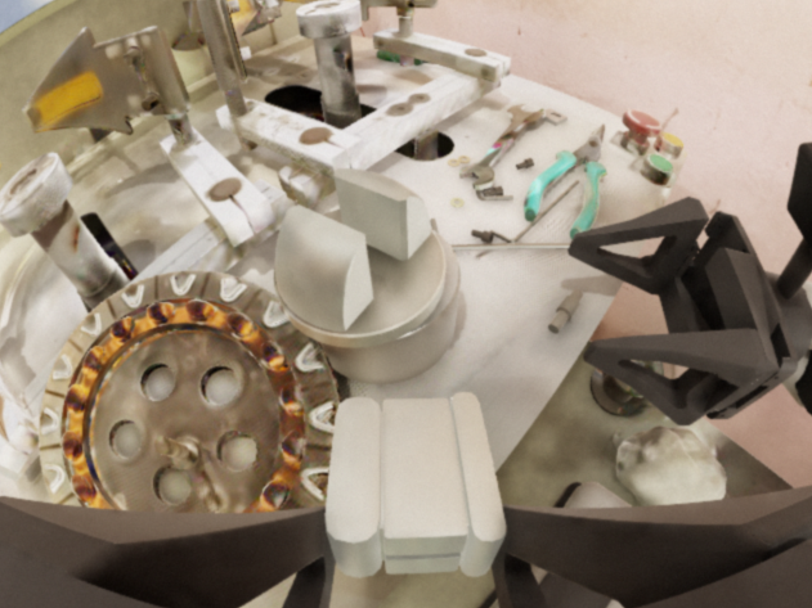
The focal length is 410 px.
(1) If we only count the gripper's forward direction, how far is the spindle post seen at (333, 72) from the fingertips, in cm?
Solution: 22.6 cm.
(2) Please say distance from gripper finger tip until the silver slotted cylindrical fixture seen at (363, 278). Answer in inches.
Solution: 3.9 in.
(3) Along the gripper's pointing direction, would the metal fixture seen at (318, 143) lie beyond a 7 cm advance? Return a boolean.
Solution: True
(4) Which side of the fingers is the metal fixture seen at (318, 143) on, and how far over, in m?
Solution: 0.056 m left.
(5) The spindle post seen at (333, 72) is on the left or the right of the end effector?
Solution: Left.
